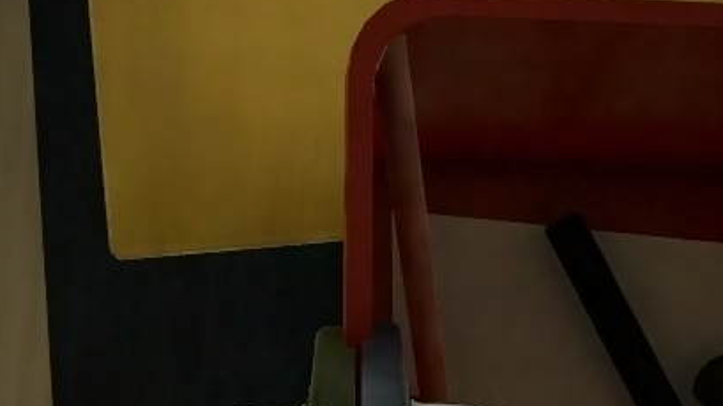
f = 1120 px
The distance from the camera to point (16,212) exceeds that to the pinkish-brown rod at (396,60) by 105 centimeters.
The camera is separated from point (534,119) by 24 centimeters.
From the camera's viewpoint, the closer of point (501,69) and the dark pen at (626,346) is point (501,69).
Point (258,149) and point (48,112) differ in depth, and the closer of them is point (258,149).
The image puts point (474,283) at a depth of 27 centimeters.
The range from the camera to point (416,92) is 22 centimeters.
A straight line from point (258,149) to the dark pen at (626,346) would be 14 centimeters long.
